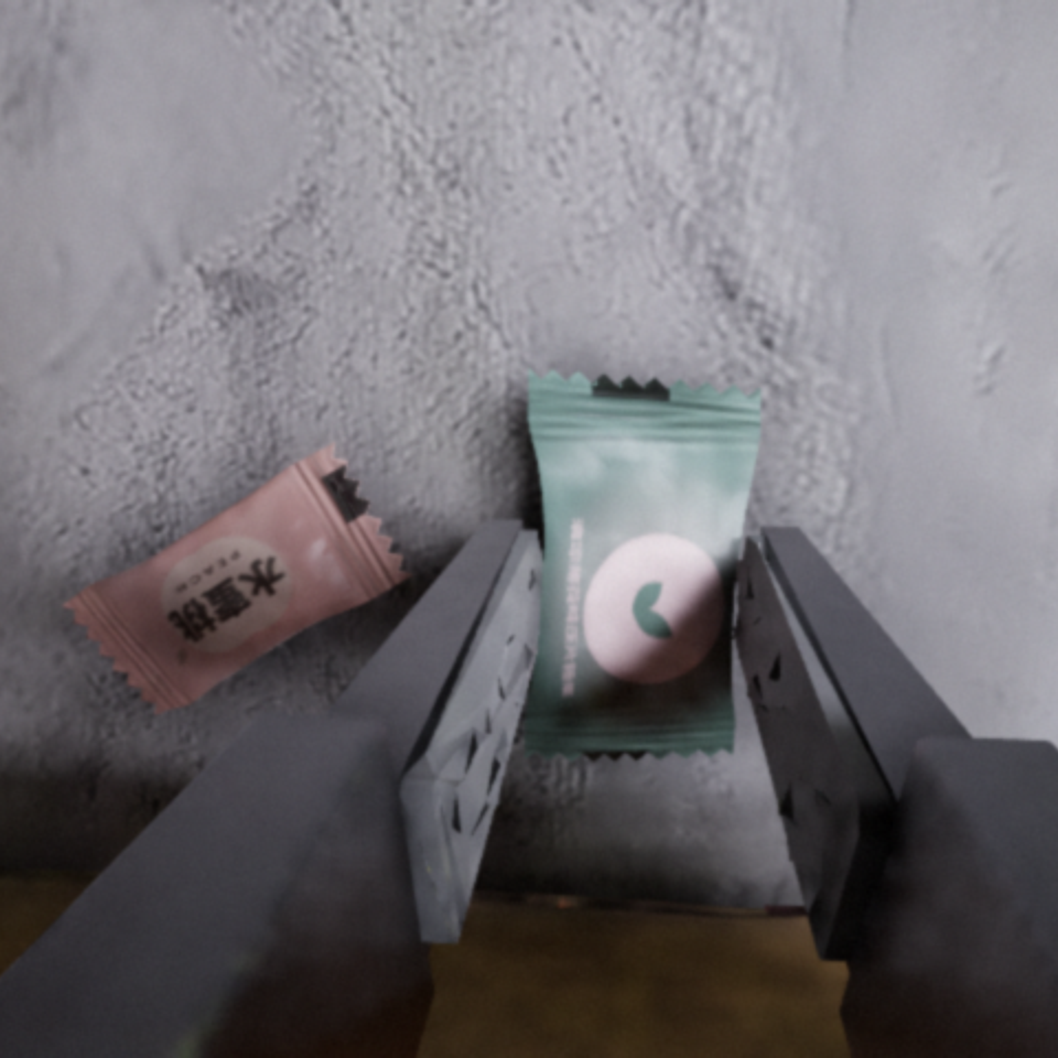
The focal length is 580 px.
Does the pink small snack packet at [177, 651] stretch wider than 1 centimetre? yep
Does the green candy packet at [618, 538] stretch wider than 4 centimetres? nope
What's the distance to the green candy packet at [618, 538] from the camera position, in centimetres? roughly 6.8 centimetres
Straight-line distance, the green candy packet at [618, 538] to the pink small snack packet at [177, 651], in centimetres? roughly 7.1 centimetres
